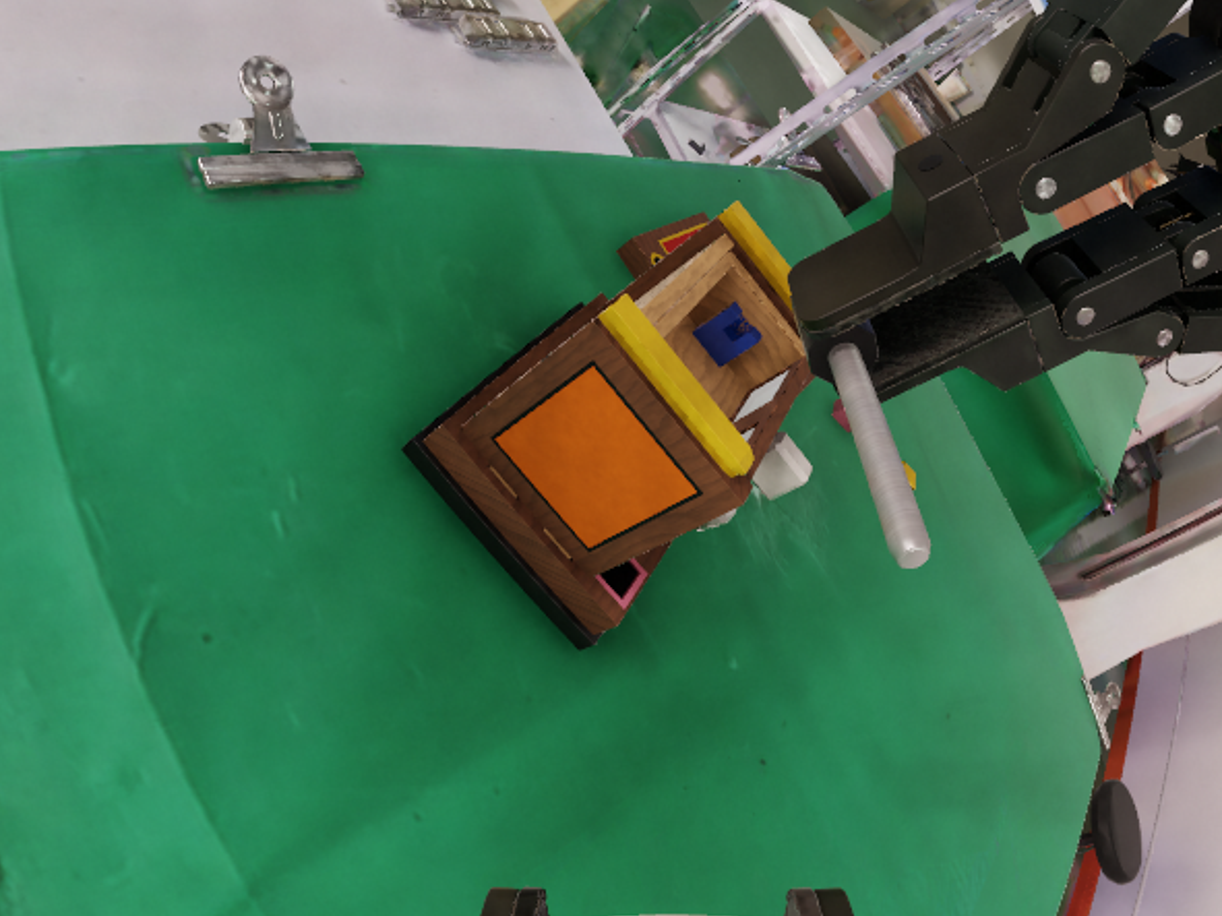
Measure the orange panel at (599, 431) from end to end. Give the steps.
Actual size: about 7.0 cm
Edge pixels: (542, 360), (682, 534)
Apparent size = sqrt((682 - 542)^2 + (534 - 360)^2) = 223 px
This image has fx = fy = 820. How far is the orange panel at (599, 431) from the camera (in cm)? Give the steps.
Depth = focal length * actual size / apparent size = 820 * 7.0 / 223 = 25.7 cm
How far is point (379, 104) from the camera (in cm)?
53.1
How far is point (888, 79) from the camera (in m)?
0.583
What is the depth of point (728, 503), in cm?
24.2
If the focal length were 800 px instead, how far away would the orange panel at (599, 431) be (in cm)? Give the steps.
Depth = focal length * actual size / apparent size = 800 * 7.0 / 223 = 25.1 cm
